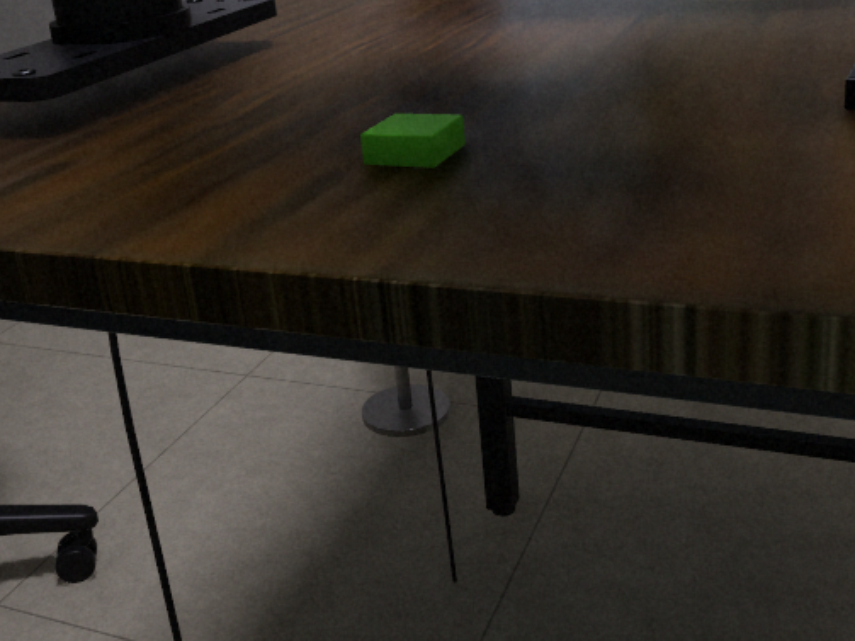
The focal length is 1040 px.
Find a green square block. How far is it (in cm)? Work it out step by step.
Location: (417, 141)
Edges: (362, 141), (465, 141)
Span in pixels = 465 − 362 = 103 px
Actual span ≈ 3.7 cm
Depth = focal length × actual span ÷ span in pixels = 1040 × 3.7 ÷ 103 = 37.4 cm
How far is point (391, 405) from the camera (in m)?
1.641
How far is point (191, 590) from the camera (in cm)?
129.2
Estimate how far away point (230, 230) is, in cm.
31.0
